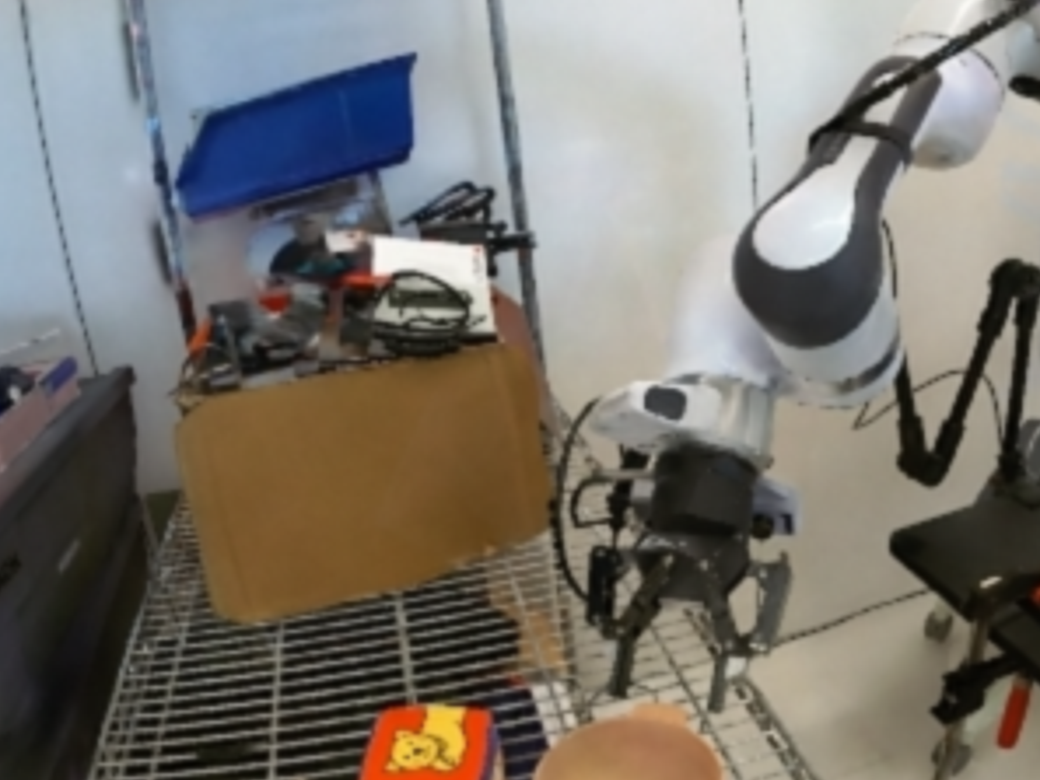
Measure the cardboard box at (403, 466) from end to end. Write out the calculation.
True size ≈ 35.5 cm
Opposite edges: (189, 510), (538, 440)
Size in the image = sqrt((538 - 189)^2 + (510 - 440)^2) = 356 px
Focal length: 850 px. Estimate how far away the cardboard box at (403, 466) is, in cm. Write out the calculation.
Distance from the camera = focal length * true size / size in the image = 850 * 35.5 / 356 = 84.8 cm
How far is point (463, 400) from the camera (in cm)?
83.6
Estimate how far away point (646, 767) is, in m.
0.534
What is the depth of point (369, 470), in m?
0.814
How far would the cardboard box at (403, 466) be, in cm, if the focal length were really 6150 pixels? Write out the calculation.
Distance from the camera = focal length * true size / size in the image = 6150 * 35.5 / 356 = 613.3 cm
